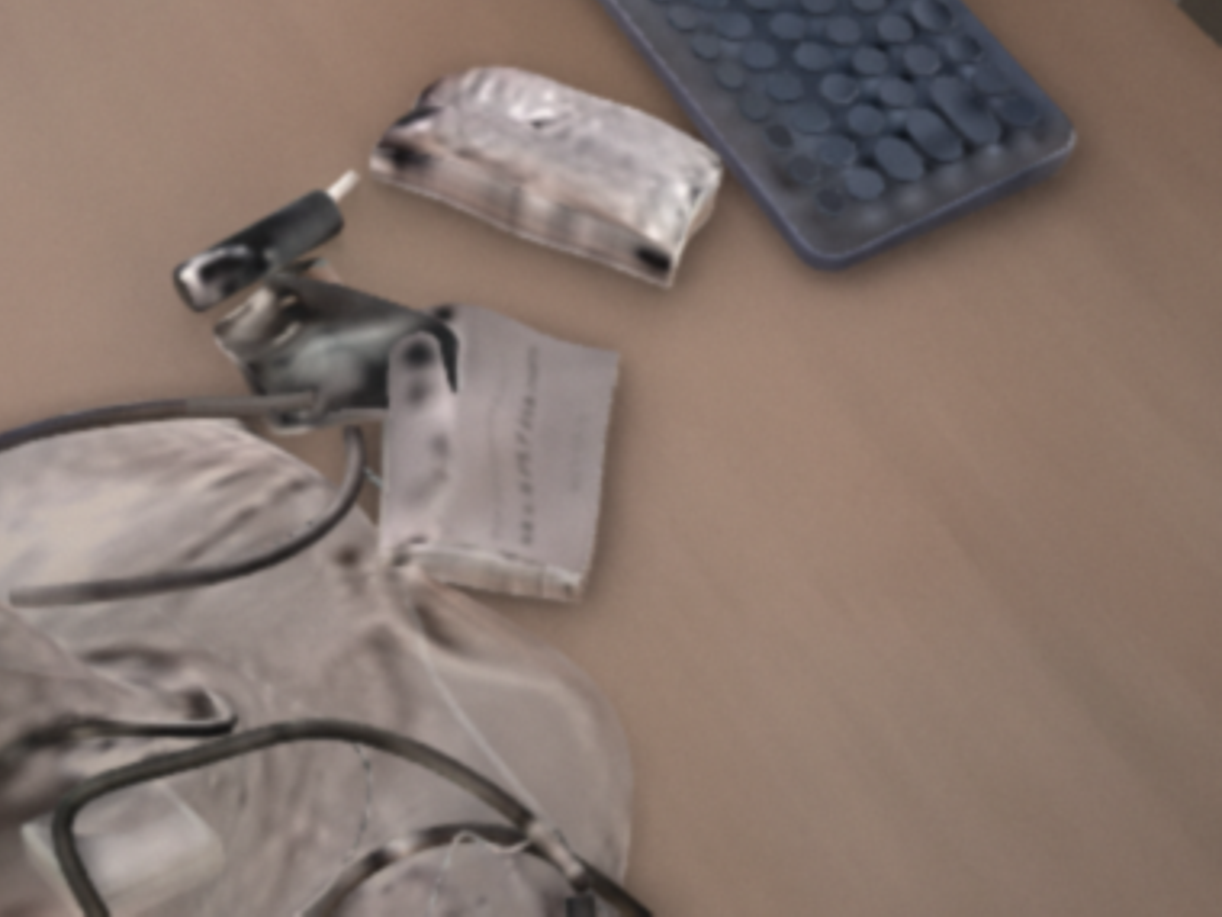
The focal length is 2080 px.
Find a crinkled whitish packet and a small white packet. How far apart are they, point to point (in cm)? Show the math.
Crinkled whitish packet: pixel (554, 188), depth ≈ 77.0 cm
Small white packet: pixel (487, 477), depth ≈ 70.5 cm
Gap across the image ≈ 10.5 cm
Depth gap = 77.0 − 70.5 = 6.5 cm
Straight-line distance = √(gap across the image² + depth gap²) = √(10.5² + 6.5²) = 12.3 cm
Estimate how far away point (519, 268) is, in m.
0.789
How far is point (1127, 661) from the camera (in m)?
0.707
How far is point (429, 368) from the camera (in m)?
0.726
